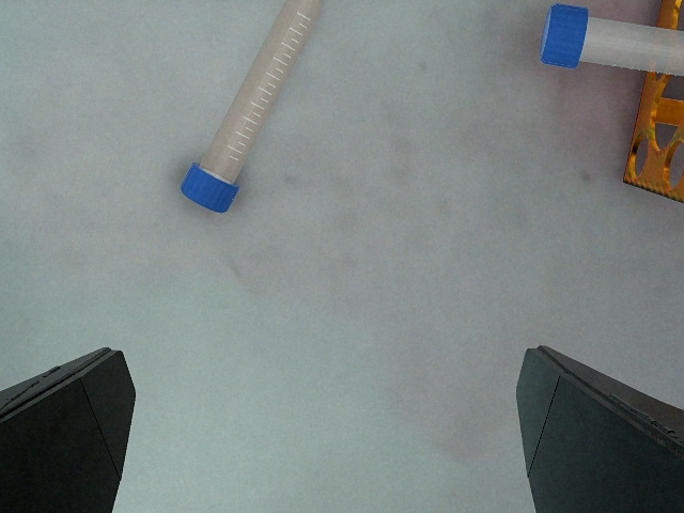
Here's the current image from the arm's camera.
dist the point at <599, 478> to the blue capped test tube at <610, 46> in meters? 0.232 metres
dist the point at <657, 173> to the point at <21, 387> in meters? 0.271 metres
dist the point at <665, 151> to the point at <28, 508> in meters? 0.276 metres
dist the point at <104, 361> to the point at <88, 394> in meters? 0.008 metres
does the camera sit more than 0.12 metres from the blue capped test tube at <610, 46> Yes
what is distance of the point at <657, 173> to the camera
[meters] 0.315 metres
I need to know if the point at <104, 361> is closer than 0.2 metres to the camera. Yes
